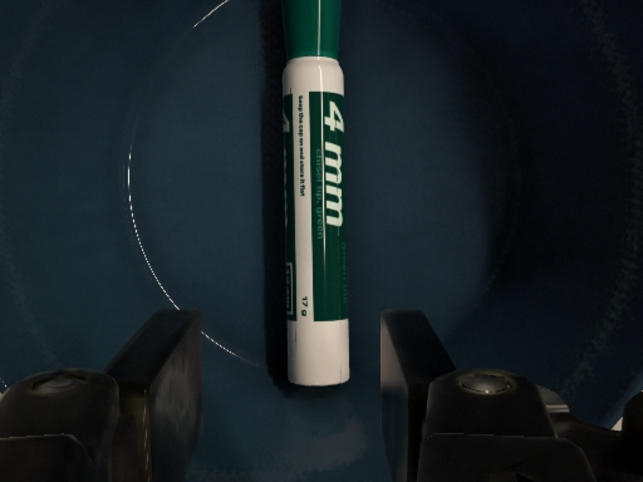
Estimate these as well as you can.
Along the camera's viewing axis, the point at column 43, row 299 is 7.1 inches out.
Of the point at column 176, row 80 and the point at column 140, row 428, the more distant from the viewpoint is the point at column 176, row 80.
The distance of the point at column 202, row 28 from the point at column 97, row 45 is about 1.4 inches.
